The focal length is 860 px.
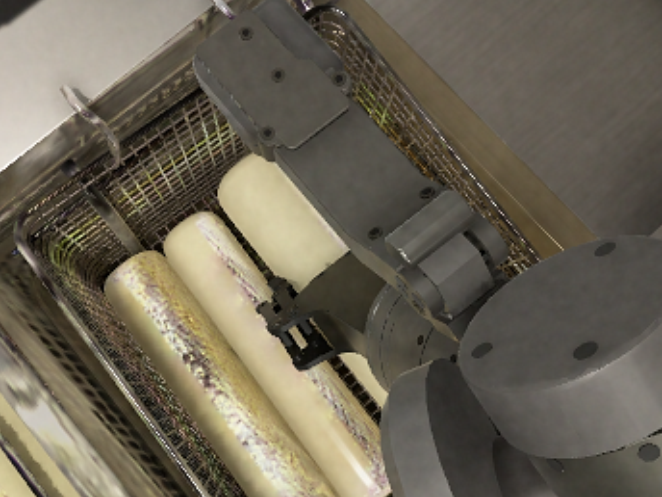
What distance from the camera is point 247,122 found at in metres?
0.289

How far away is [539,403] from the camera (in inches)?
7.29

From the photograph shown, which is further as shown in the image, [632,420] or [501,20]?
[501,20]

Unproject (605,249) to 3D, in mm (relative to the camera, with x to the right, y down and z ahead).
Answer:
(67, 0, 215)

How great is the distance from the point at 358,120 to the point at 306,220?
159 mm

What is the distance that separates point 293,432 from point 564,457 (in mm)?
291

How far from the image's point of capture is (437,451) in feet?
0.635

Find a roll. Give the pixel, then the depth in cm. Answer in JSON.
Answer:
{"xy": [301, 488], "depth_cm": 44.7}

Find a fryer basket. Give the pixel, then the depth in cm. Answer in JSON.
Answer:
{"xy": [93, 320], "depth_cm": 42.1}

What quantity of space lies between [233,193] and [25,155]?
11.5 cm

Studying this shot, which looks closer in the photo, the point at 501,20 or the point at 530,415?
the point at 530,415

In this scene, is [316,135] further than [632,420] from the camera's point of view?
Yes

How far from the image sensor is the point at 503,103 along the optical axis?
2.080ft

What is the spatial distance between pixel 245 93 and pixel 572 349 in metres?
0.148

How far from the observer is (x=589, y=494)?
198 millimetres

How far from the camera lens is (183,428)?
1.458 feet

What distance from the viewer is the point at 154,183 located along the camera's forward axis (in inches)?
18.17

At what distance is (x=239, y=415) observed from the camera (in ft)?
1.491

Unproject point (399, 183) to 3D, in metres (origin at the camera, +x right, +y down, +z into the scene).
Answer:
(0.022, -0.021, 0.279)
